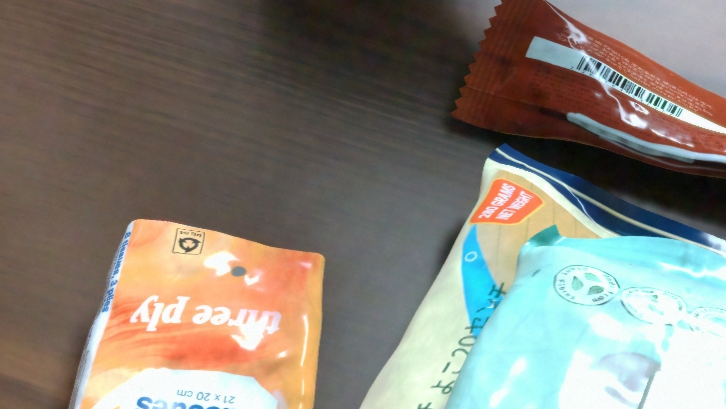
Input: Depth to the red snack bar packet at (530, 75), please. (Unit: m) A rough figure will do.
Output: 0.50 m.
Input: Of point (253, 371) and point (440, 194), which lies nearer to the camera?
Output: Point (253, 371).
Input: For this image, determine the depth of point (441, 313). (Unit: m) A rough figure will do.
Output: 0.40 m.
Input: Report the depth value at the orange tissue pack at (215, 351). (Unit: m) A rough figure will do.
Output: 0.40 m.
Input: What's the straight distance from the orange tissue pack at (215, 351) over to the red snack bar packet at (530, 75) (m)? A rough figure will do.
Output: 0.16 m.
